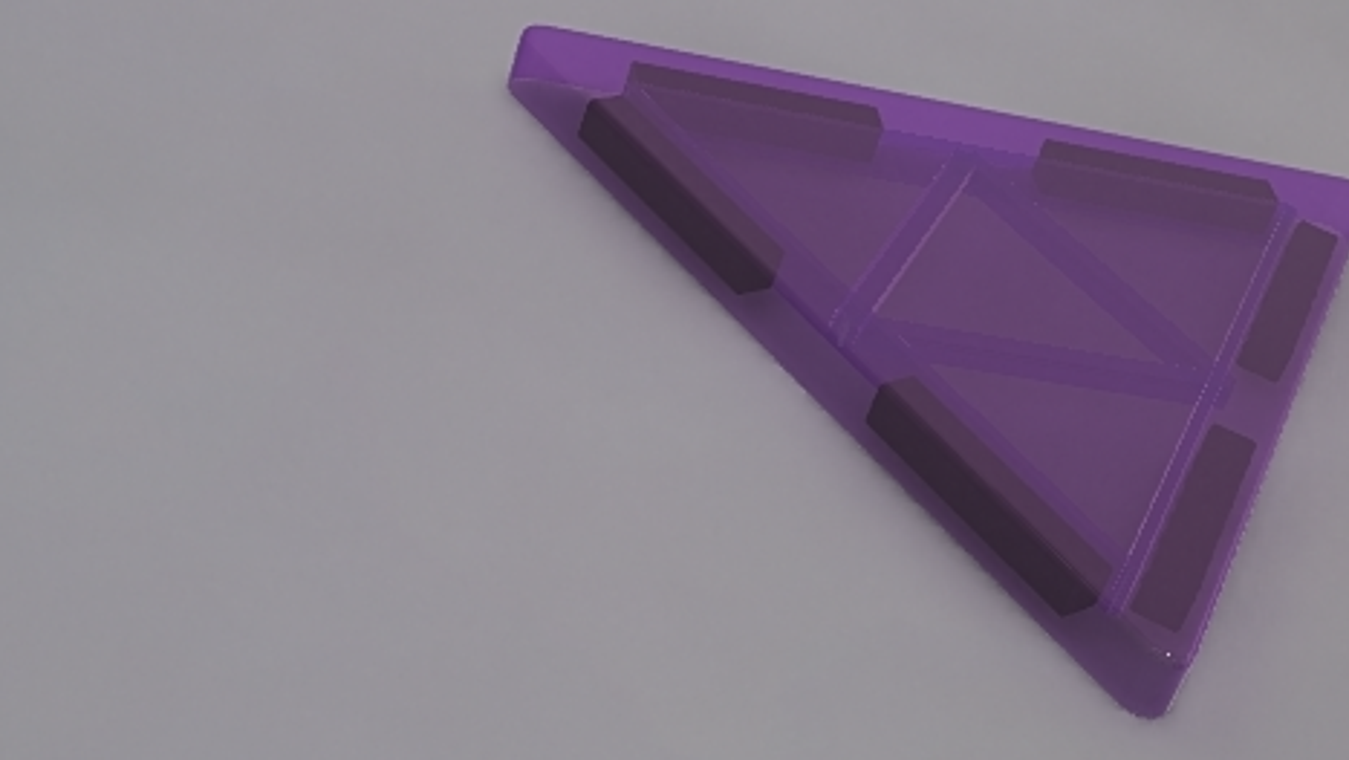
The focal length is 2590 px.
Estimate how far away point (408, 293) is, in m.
0.169
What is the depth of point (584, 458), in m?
0.161
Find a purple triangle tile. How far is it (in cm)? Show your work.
Location: (1024, 359)
Endpoints: (630, 212), (1270, 457)
Apparent span = √((1270 - 630)² + (457 - 212)²) = 685 px
Actual span ≈ 4.7 cm
Distance = focal length · actual span / apparent span = 2590 · 4.7 / 685 = 17.8 cm
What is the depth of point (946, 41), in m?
0.222
